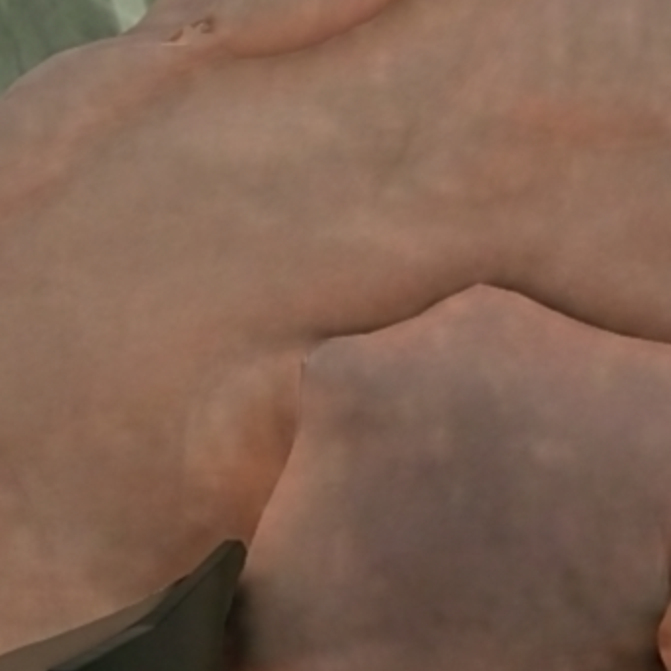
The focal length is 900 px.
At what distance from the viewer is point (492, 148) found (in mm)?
126

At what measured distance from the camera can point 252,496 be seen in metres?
0.152

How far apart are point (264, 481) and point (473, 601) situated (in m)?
0.047

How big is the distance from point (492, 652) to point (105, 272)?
75 millimetres

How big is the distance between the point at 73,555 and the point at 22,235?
0.168ft

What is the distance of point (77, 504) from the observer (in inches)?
5.62

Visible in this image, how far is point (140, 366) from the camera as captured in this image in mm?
136

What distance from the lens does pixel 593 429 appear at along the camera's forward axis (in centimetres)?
11.4

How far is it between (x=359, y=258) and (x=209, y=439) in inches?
1.39

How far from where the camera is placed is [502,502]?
11.3 cm

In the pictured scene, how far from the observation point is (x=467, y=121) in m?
0.126

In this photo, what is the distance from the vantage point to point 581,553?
11.4cm

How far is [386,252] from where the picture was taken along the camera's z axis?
0.430ft

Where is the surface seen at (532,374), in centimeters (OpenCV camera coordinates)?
(2.6, 0.5, 11.6)

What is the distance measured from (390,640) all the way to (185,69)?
0.267ft

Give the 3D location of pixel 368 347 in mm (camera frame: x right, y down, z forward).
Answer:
(5, 2, 120)

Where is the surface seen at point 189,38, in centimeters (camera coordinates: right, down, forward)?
(-1.9, -3.8, 12.9)
